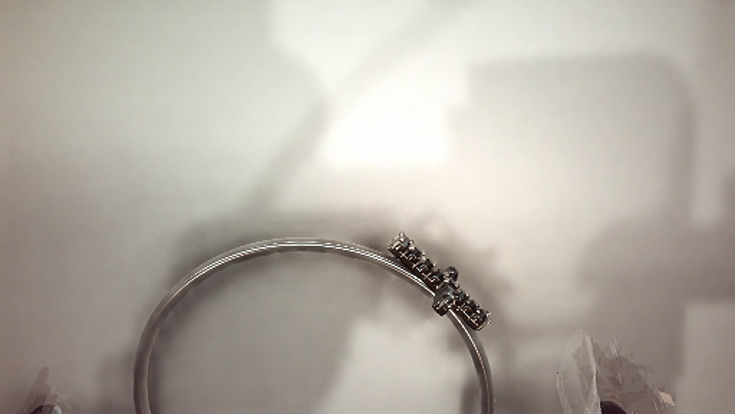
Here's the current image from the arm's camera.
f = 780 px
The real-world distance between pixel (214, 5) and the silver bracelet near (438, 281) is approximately 4.7 cm.
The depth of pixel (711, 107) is 10.8 cm.
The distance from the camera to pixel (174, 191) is 10.9 cm.
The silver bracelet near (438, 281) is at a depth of 10.6 cm.
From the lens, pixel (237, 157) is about 10.8 cm away.
